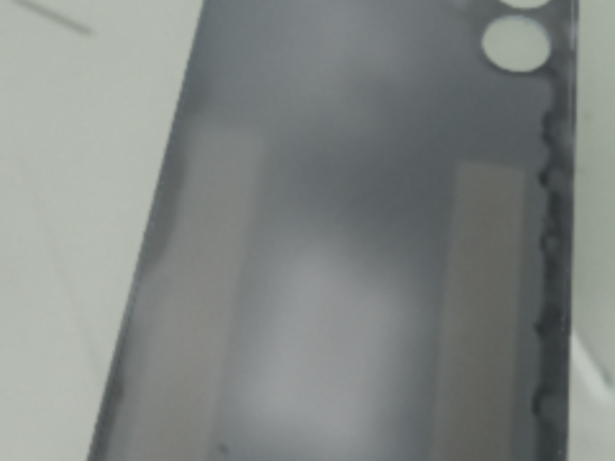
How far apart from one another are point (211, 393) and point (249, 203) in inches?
1.42

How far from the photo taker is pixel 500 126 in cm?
14.9

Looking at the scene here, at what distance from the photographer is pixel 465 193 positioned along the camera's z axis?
142mm

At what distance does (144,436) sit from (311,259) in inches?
1.65

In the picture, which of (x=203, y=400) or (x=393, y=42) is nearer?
(x=203, y=400)

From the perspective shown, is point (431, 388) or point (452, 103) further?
point (452, 103)

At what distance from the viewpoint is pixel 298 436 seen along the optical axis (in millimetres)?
120

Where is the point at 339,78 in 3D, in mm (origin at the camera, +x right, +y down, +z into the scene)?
(6, -29, 152)

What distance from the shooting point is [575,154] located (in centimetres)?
14.5

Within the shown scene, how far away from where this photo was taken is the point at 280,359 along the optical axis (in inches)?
4.97

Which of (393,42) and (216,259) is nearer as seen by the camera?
(216,259)

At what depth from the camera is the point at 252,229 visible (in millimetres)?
137

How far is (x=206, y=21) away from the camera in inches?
6.20

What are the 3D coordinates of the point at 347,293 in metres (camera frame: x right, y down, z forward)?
(0.007, 0.011, 0.132)

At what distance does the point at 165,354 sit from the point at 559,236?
73 mm

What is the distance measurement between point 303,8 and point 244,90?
0.075 feet

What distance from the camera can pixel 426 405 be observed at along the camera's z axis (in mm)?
124
